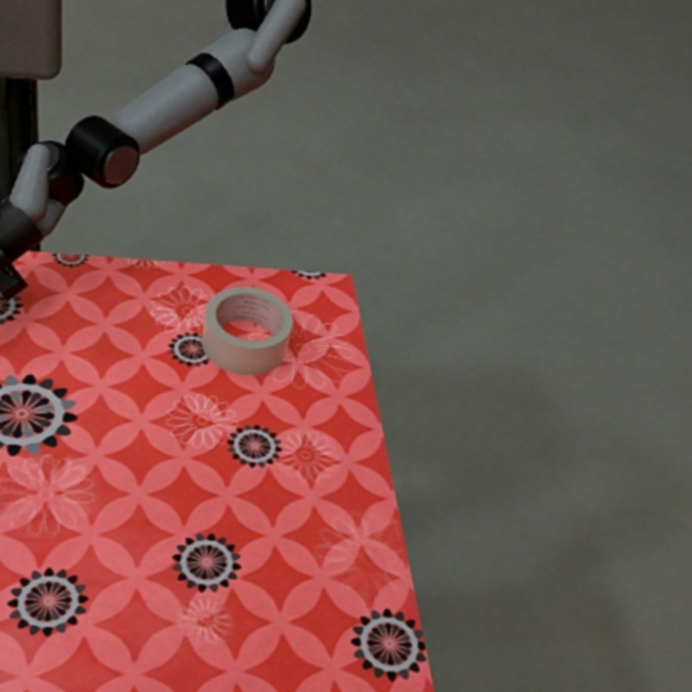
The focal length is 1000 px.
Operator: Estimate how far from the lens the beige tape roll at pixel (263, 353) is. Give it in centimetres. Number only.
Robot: 113
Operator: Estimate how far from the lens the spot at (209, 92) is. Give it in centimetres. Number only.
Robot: 115
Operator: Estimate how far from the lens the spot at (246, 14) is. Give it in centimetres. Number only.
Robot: 118
